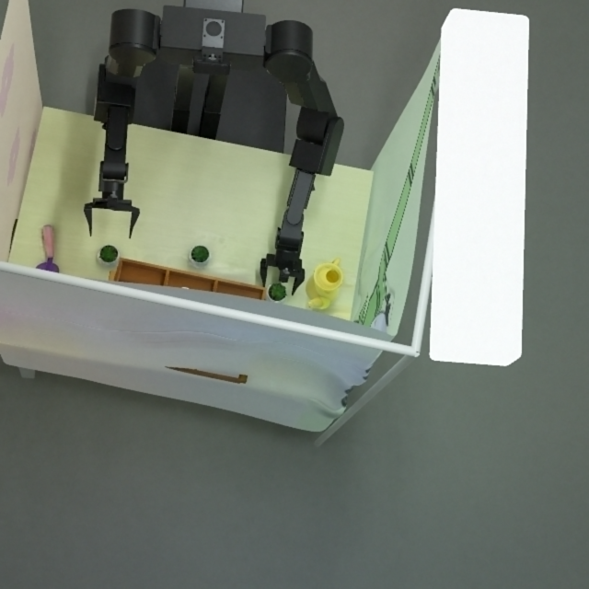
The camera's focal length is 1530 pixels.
The range from the camera to the purple trowel at pixel (50, 242) is four hundred thirty-three centimetres.
The 3D distance between the spot at (268, 323) and the yellow watering can at pixel (323, 284) comes to ninety-three centimetres.
The spot at (126, 184) is at a depth of four hundred forty-two centimetres.
In terms of distance to the camera, between the spot at (379, 473) and the succulent at pixel (108, 259) the larger belongs to the spot at (379, 473).
When the spot at (421, 574) and the yellow watering can at pixel (323, 284) are compared by distance to the camera, the closer is the yellow watering can at pixel (323, 284).
The camera sees the spot at (540, 123) at a depth of five hundred forty-one centimetres.
From the look of it, the spot at (213, 307) is three hundred thirty-nine centimetres from the camera.
